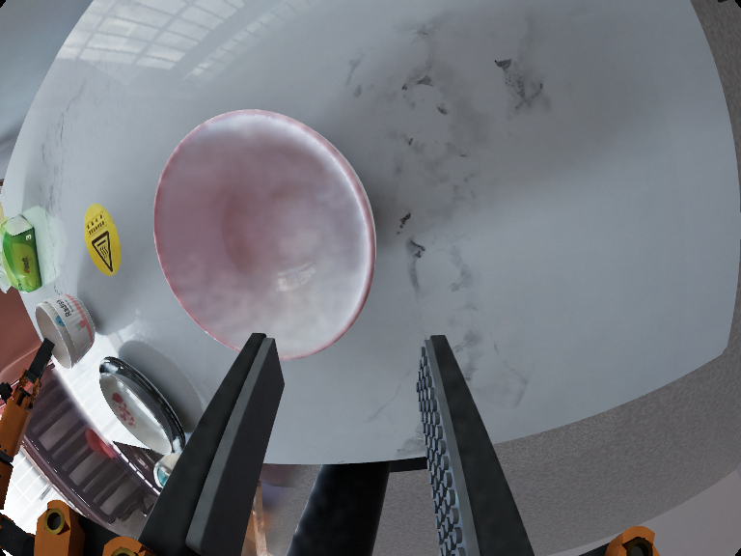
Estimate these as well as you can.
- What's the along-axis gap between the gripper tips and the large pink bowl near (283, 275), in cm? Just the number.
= 14.4
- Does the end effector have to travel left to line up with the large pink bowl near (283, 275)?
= yes
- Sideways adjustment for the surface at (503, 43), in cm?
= 9.9 to the right
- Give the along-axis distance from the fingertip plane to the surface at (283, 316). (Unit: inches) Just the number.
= 4.5
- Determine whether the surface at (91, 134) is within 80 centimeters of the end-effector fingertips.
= yes
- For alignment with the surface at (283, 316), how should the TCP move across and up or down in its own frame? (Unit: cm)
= 5.7 to the left, 5.9 down
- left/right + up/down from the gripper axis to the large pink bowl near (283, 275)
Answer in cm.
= 6.2 to the left, 3.9 down
